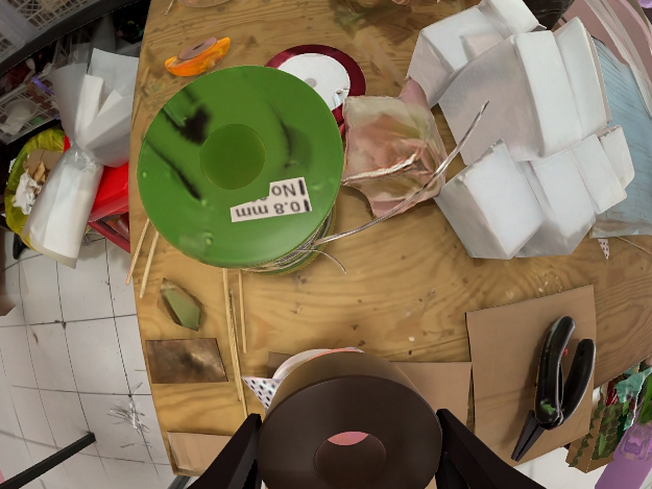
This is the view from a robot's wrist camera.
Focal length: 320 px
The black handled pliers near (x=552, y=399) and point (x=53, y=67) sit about 983mm from each other.
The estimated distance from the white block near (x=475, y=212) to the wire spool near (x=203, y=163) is 158mm.
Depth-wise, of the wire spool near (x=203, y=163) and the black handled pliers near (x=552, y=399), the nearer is the wire spool.
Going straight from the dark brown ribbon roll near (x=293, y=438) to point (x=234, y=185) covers 151mm.
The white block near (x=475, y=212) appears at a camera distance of 184mm.
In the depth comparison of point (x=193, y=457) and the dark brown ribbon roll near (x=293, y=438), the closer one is the dark brown ribbon roll near (x=293, y=438).
